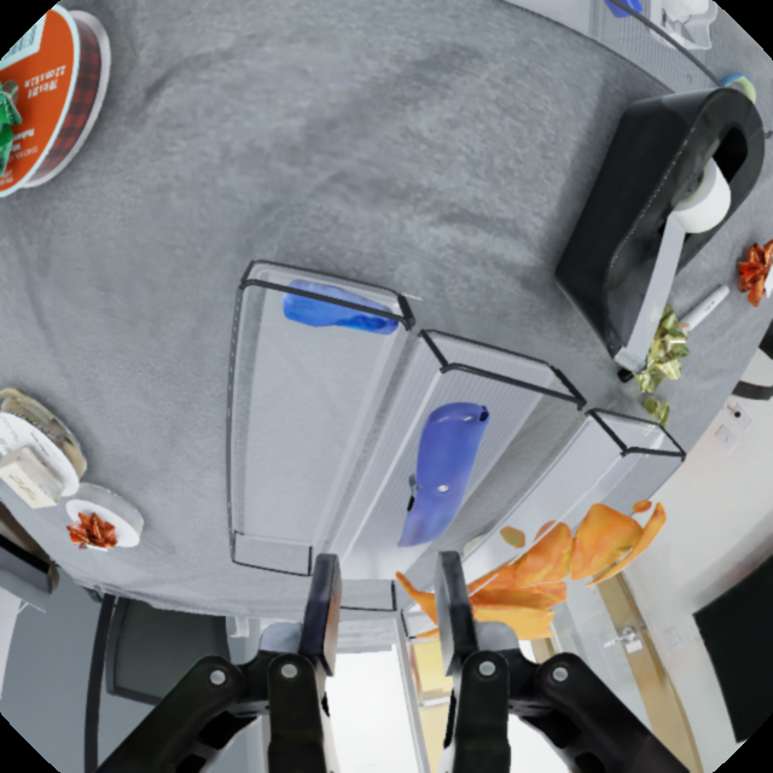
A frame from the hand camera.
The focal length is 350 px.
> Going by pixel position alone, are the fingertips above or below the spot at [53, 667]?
Above.
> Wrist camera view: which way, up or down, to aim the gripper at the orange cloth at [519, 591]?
Down.
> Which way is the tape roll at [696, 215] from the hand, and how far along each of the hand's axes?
139 millimetres to the right, 135 millimetres up and 44 millimetres forward.
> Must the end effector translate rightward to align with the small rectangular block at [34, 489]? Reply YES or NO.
NO.
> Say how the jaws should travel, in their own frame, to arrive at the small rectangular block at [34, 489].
275 millimetres to the left, 35 millimetres down and 43 millimetres forward.
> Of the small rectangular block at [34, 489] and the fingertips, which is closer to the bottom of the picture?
The fingertips.
